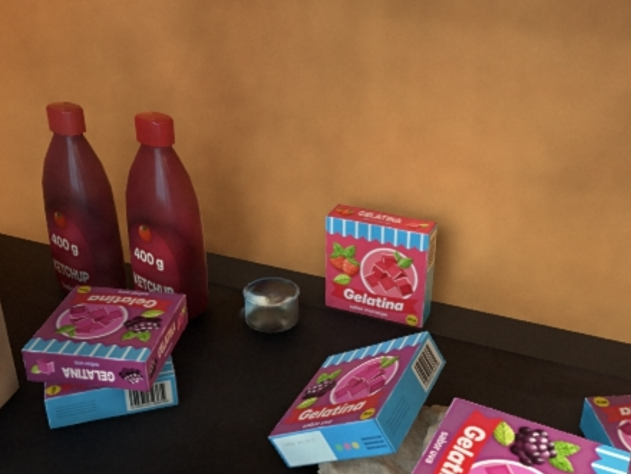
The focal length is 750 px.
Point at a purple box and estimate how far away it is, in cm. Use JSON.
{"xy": [99, 351], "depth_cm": 51.2}
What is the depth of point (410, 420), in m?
0.453
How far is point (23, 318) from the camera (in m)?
0.643
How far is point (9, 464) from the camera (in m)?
0.489
